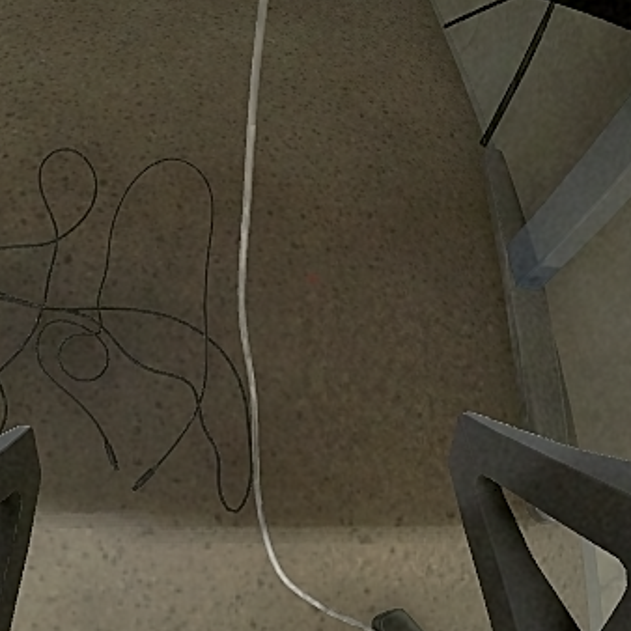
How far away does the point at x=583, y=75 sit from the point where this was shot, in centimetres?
~84.8 centimetres.
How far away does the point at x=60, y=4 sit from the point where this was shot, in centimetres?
~98.0 centimetres.
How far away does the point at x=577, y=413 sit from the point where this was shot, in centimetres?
~83.8 centimetres.
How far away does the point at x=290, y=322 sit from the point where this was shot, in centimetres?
~81.1 centimetres.
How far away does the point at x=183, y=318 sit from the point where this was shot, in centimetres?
~76.4 centimetres.
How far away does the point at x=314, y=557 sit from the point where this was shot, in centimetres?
~67.4 centimetres.
